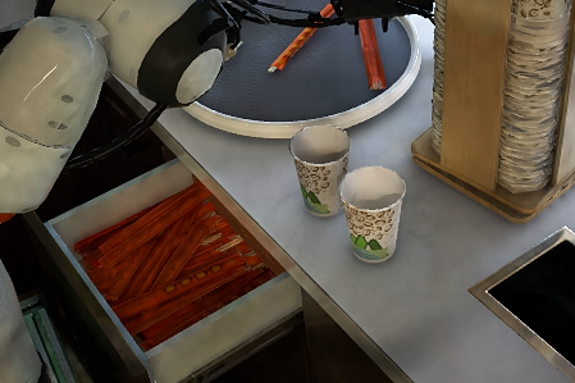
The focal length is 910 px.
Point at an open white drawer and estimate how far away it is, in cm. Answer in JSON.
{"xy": [219, 349], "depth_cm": 133.4}
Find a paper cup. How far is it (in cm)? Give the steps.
Pixel: (328, 144)
Edge pixels: (320, 124), (320, 216)
Apparent size = 216 − 124 = 92 px
True size ≈ 13.5 cm
Distance from the camera = focal length × true size ÷ apparent size = 910 × 13.5 ÷ 92 = 133.5 cm
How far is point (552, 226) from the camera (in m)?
1.304
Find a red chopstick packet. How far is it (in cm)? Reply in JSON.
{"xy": [369, 39], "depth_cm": 164.0}
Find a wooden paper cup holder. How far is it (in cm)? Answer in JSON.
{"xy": [468, 4], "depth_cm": 116.1}
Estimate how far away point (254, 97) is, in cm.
153.3
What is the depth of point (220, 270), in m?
1.450
